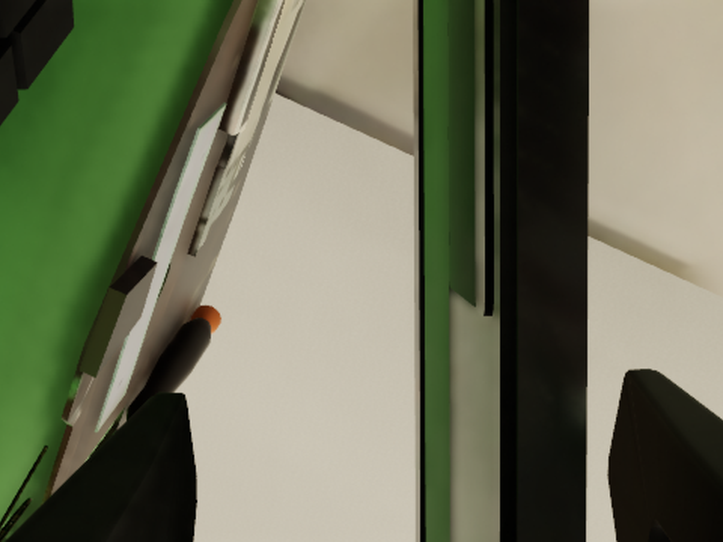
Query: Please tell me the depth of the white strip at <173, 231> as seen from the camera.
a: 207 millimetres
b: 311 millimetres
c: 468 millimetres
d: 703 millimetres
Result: b
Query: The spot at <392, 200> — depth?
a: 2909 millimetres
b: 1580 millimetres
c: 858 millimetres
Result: b
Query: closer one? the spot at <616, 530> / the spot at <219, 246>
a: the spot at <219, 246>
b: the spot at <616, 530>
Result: b
